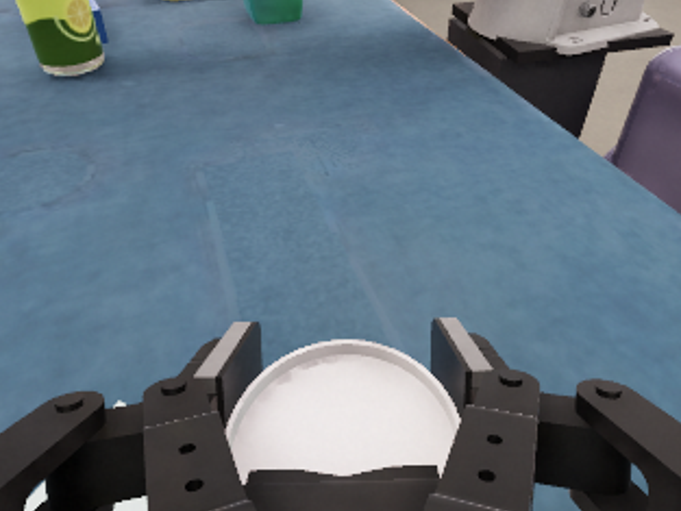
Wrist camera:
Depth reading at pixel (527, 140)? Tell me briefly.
15.7 inches or so.
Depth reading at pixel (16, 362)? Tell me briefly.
10.4 inches or so.
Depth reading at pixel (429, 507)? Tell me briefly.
2.5 inches or so.
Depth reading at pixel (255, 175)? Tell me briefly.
14.8 inches or so.
